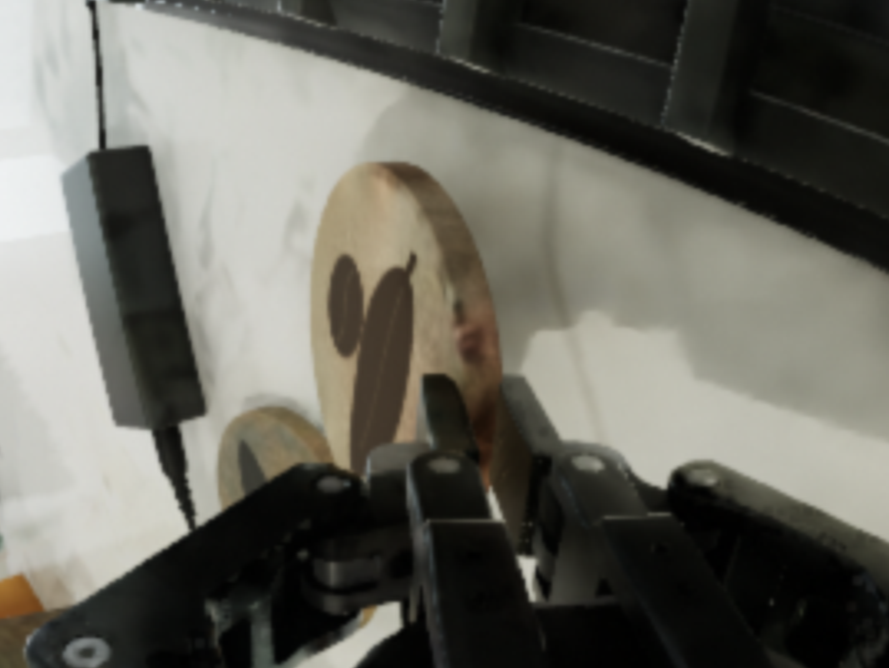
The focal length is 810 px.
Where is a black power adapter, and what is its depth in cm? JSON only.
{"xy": [110, 282], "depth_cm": 34.2}
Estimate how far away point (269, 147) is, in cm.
28.3
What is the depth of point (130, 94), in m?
0.363
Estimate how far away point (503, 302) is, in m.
0.213
